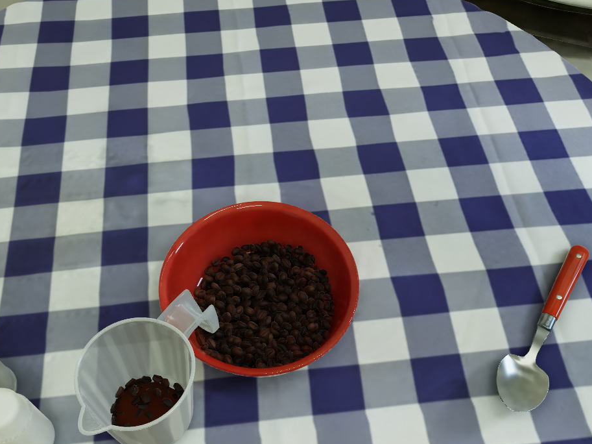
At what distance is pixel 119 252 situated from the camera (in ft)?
2.068

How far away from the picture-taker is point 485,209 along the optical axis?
0.669m

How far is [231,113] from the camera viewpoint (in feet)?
2.422

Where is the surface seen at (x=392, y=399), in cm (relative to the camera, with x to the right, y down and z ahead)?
(7.9, 14.4, 55.3)

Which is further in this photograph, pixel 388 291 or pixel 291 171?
pixel 291 171

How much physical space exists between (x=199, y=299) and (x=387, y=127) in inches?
11.22

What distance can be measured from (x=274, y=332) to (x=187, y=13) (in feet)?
1.507

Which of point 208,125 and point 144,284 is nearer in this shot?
point 144,284

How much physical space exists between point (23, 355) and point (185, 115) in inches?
11.94

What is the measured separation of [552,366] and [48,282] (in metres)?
0.446

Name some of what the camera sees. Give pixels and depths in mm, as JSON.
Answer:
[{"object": "clear container", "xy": [153, 354], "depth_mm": 532}, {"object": "spoon", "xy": [524, 393], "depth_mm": 551}, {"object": "red bowl", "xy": [319, 241], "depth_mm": 592}]

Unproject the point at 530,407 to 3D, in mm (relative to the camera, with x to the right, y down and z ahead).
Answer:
(183, 145, 531)

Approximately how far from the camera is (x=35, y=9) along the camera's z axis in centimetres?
83.8

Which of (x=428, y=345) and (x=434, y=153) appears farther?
(x=434, y=153)

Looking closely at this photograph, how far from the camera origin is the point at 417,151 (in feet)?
2.333

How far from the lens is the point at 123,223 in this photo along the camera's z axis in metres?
0.650

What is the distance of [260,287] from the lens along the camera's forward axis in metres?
0.603

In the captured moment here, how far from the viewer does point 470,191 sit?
2.234 ft
